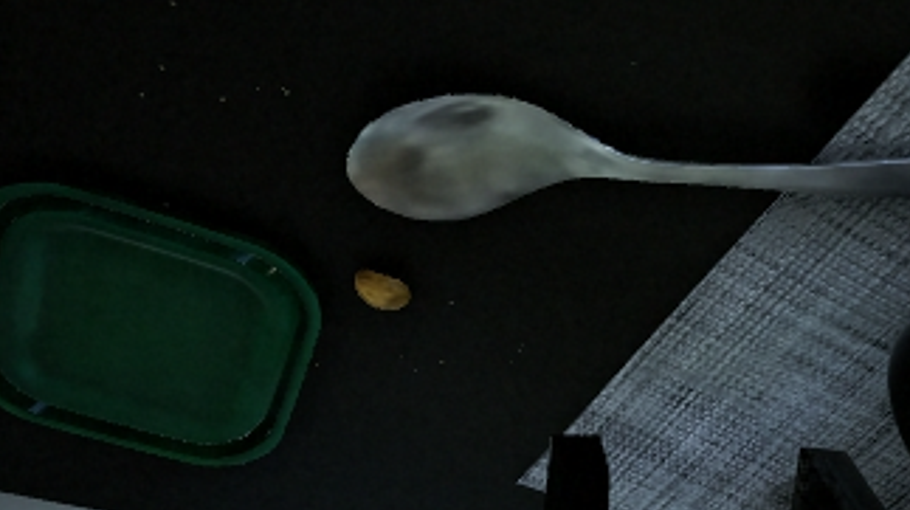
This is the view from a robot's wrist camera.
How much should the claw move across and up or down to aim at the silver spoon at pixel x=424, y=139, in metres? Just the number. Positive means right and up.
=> [-0.048, 0.038]
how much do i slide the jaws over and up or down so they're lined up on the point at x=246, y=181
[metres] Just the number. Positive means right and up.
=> [-0.093, 0.025]
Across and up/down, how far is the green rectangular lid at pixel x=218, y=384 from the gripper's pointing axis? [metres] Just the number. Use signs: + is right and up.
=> [-0.112, -0.038]
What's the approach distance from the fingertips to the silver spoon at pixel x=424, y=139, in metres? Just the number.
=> 0.111
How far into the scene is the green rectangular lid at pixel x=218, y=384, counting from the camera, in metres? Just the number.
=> 0.323
